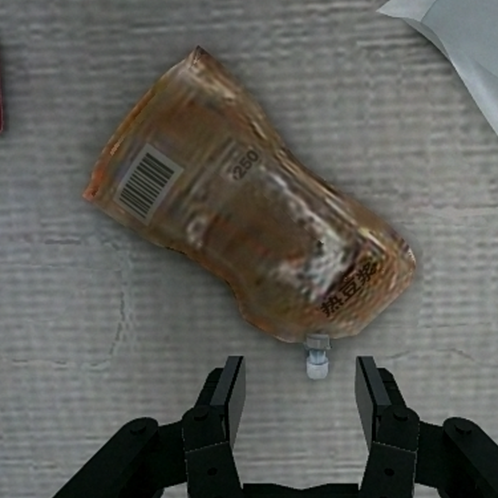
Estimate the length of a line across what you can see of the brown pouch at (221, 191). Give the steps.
Real size ~ 18.0 cm
Opposite edges: (131, 112), (370, 321)
Size in the image = sqrt((370 - 131)**2 + (321 - 112)**2) = 317 px
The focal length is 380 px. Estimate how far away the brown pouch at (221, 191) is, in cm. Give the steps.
Depth = focal length * real size / size in the image = 380 * 18.0 / 317 = 21.6 cm
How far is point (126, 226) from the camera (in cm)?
22.9
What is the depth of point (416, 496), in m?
0.282
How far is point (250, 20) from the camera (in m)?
0.214
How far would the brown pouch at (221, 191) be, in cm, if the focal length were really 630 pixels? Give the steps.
Depth = focal length * real size / size in the image = 630 * 18.0 / 317 = 35.8 cm
